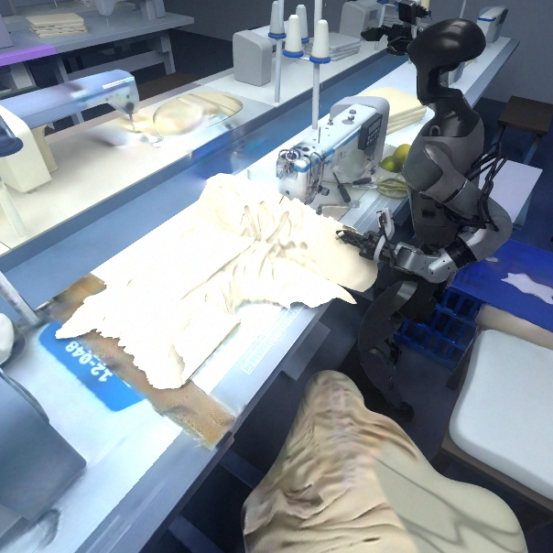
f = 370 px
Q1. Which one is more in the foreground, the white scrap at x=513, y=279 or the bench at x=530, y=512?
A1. Of the two, the white scrap at x=513, y=279 and the bench at x=530, y=512, the one nearest the camera is the bench.

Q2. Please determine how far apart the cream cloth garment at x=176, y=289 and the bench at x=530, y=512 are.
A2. The bench at x=530, y=512 lies at a distance from the cream cloth garment at x=176, y=289 of about 105 centimetres.

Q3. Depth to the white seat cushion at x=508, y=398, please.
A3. The white seat cushion at x=508, y=398 appears at a camera distance of 97 centimetres.

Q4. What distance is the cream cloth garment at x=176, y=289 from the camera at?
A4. In this image, the depth of the cream cloth garment at x=176, y=289 is roughly 81 centimetres.

